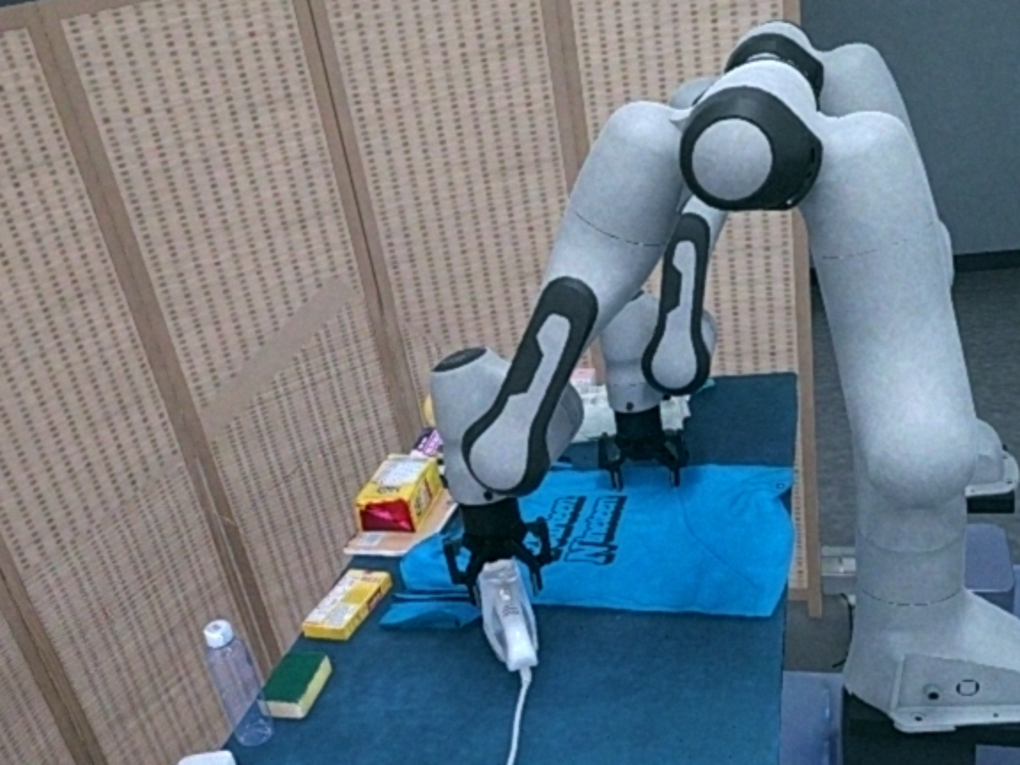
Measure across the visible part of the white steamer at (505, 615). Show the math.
Actual span ≈ 6.7 cm
Edge pixels: (483, 620), (531, 610)
Span in the image = √((531 - 483)² + (620 - 610)²) = 49 px
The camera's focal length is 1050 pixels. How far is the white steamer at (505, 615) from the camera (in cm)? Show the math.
Distance from the camera = focal length · actual span / span in the image = 1050 · 6.7 / 49 = 143.6 cm
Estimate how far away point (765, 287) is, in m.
2.31
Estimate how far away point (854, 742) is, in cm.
120.4
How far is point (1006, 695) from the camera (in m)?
1.13
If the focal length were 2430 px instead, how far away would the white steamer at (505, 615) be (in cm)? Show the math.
Distance from the camera = focal length · actual span / span in the image = 2430 · 6.7 / 49 = 332.3 cm
